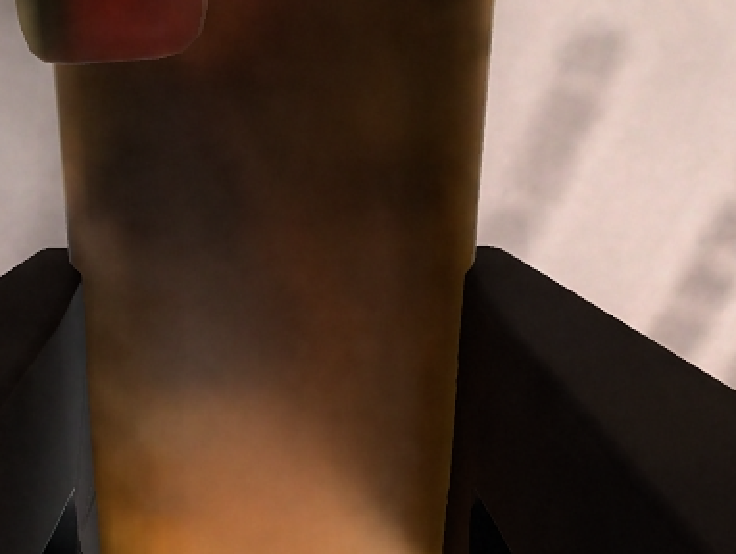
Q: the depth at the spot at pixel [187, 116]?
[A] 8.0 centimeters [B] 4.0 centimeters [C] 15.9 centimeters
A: A
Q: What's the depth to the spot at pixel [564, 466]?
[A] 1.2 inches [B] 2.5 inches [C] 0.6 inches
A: B
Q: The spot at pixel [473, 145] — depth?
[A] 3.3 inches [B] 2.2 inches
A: A
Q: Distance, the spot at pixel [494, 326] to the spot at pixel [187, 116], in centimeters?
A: 1.7 centimeters
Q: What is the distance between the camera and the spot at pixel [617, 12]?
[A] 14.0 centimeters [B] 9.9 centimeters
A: A
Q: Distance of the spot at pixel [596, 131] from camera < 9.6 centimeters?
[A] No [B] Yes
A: A
